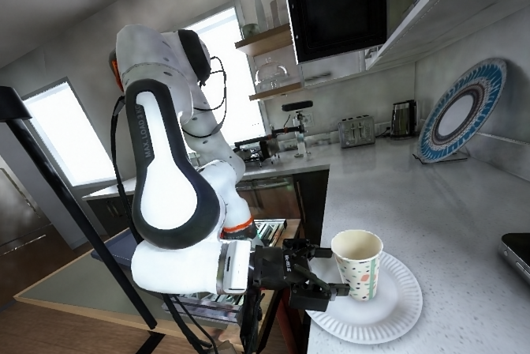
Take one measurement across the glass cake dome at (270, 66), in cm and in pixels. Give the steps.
Real size ≈ 19.9 cm
Edges: (257, 70), (282, 64)
Apparent size = √((282 - 257)² + (70 - 64)²) = 26 px
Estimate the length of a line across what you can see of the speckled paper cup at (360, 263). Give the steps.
Real size ≈ 7.9 cm
Edges: (339, 271), (380, 257)
Apparent size = √((380 - 339)² + (271 - 257)²) = 43 px
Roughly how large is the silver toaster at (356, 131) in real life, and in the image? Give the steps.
Real size ≈ 24.7 cm
Edges: (339, 134), (374, 128)
Apparent size = √((374 - 339)² + (134 - 128)²) = 36 px
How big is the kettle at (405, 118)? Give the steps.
Real size ≈ 23.7 cm
Edges: (405, 100), (405, 136)
Apparent size = 136 - 100 = 36 px
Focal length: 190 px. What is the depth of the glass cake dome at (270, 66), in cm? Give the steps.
Distance from the camera = focal length × real size / apparent size = 190 × 19.9 / 26 = 145.4 cm
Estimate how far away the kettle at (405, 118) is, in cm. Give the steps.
Distance from the camera = focal length × real size / apparent size = 190 × 23.7 / 36 = 125.1 cm
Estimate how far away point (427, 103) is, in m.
1.299
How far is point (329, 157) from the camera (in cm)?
137.6
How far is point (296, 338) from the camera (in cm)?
87.0
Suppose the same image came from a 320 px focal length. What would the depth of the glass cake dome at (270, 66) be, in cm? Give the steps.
Distance from the camera = focal length × real size / apparent size = 320 × 19.9 / 26 = 244.9 cm
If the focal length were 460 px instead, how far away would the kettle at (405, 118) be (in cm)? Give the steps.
Distance from the camera = focal length × real size / apparent size = 460 × 23.7 / 36 = 302.8 cm
